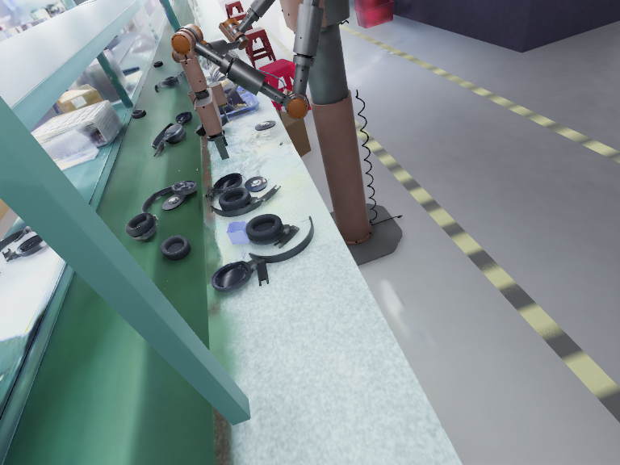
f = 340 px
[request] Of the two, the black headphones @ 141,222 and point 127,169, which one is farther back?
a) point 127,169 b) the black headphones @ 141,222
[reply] a) point 127,169
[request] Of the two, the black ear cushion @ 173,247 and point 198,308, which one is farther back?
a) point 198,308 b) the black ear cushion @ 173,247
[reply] b) the black ear cushion @ 173,247
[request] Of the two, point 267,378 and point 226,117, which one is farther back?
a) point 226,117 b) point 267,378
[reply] a) point 226,117
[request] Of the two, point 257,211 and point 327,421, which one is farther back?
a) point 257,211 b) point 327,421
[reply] a) point 257,211
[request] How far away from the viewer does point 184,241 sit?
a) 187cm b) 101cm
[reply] b) 101cm
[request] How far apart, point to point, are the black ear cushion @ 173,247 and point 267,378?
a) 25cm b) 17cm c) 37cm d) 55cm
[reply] d) 55cm
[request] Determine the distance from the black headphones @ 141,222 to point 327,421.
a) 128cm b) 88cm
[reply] b) 88cm
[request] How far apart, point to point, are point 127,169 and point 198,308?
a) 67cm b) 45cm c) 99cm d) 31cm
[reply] c) 99cm
